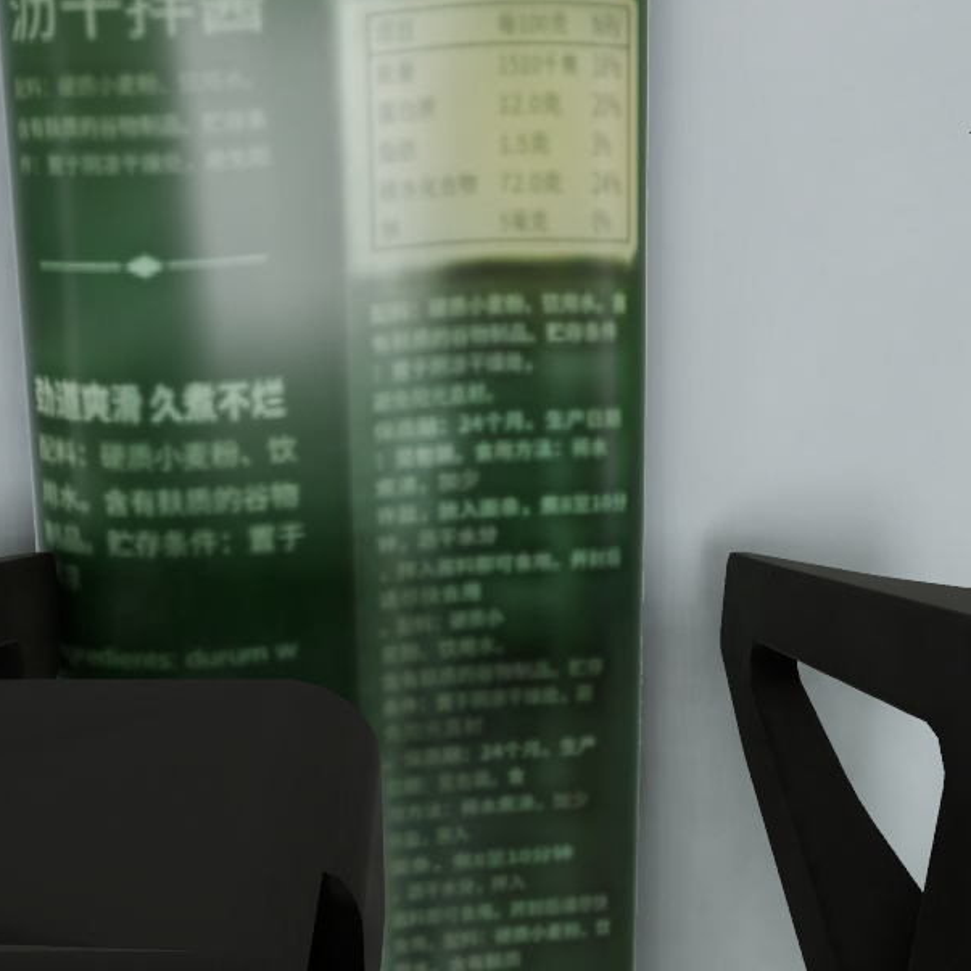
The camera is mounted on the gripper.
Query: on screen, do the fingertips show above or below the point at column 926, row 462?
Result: In the image, the fingertips are below the point at column 926, row 462.
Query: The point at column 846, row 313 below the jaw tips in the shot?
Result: No.
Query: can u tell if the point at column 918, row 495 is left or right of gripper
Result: Right, no doubt.
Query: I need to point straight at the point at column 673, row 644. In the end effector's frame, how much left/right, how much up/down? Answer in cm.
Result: Move the gripper 4.3 centimetres right and 1.8 centimetres down.
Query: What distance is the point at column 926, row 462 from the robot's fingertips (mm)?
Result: Approximately 84 millimetres.
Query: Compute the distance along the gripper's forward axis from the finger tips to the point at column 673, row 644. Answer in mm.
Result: 18 millimetres along the approach axis.
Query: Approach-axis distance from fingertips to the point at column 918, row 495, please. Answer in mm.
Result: I'd say 23 millimetres.
